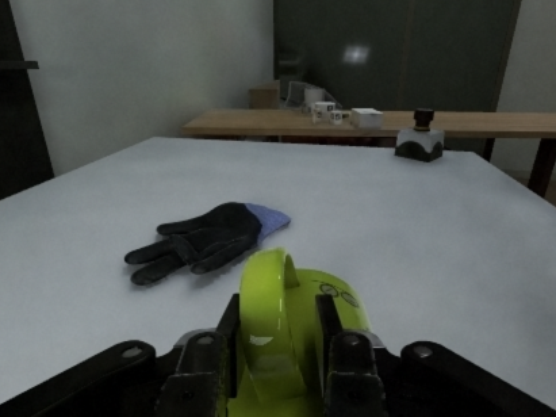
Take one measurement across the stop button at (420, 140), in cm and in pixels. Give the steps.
True size ≈ 10.6 cm
Endpoints: (417, 160), (426, 109)
Size in the image = sqrt((426 - 417)^2 + (160 - 109)^2) = 52 px
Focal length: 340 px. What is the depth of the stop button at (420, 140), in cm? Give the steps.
Depth = focal length * true size / size in the image = 340 * 10.6 / 52 = 69.3 cm
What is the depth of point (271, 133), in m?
1.27
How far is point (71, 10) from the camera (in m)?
0.92
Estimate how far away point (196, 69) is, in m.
1.64
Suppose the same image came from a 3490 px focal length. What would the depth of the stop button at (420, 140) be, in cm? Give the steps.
Depth = focal length * true size / size in the image = 3490 * 10.6 / 52 = 711.4 cm
